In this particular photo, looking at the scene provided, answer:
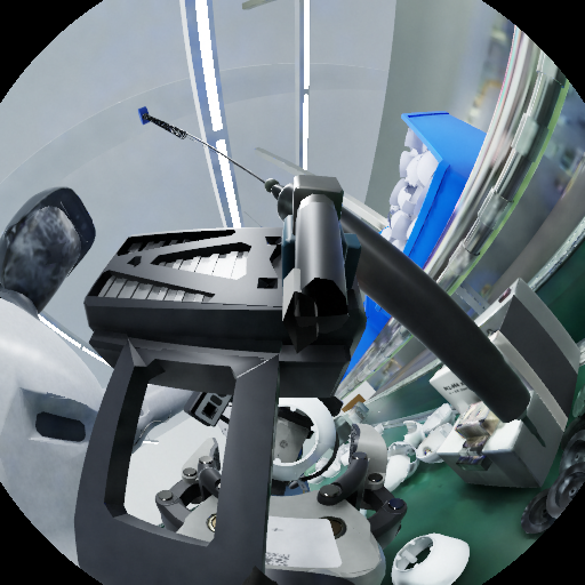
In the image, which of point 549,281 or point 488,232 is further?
point 549,281

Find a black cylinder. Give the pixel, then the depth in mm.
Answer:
[426, 325], 120 mm

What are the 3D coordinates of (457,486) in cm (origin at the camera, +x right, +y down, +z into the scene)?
(20.4, 23.9, 17.6)

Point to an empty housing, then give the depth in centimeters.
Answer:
(323, 421), 14.8 centimeters

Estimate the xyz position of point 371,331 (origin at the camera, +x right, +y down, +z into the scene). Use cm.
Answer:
(22.2, 11.0, 63.9)

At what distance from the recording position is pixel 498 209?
0.573 feet

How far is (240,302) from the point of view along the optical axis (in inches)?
1.68

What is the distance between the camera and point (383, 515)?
6.4 cm

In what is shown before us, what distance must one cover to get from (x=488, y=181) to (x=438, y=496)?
1.276 ft

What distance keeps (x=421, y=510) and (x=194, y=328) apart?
0.362 metres

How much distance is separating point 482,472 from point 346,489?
0.646 ft

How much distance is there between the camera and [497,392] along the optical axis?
9.3cm

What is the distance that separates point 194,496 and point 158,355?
0.366 ft

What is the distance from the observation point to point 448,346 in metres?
0.113

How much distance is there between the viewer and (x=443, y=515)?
0.476ft

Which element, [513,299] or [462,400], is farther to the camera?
[462,400]

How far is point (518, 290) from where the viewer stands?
172 mm

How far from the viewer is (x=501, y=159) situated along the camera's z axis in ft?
0.515

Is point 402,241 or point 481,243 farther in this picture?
point 402,241
